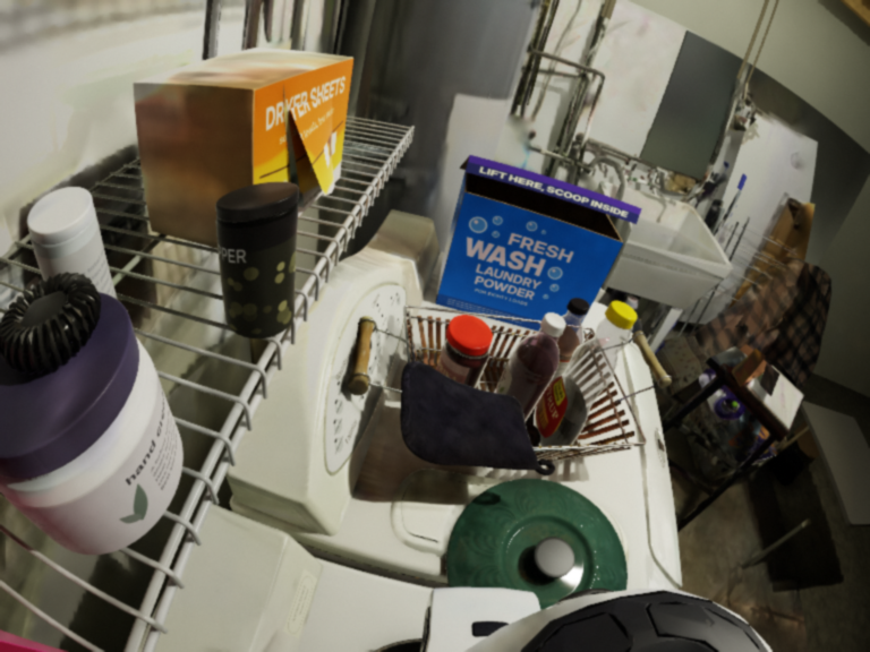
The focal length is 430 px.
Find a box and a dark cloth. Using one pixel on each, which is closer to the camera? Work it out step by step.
Box: pixel (265, 122), depth ~ 25.1 cm
Dark cloth: pixel (496, 421), depth ~ 50.4 cm
Compare the depths: 25.1 < 50.4
Answer: box
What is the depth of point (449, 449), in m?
0.457
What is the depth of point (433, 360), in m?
0.691
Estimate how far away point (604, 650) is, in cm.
7.0
